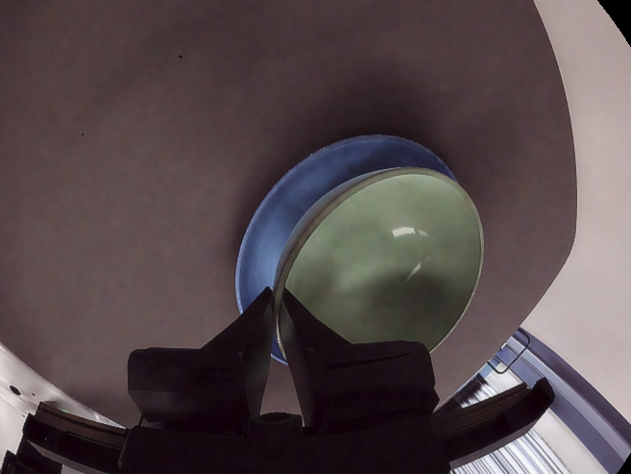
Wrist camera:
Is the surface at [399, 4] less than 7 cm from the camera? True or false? false
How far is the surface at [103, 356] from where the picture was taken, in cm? Depth: 17.2 cm.
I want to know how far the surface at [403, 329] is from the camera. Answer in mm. It's about 184 mm away.
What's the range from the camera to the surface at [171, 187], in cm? About 15.2 cm.
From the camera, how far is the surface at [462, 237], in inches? Its depth is about 6.2 in.
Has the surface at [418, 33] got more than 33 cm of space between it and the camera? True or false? false
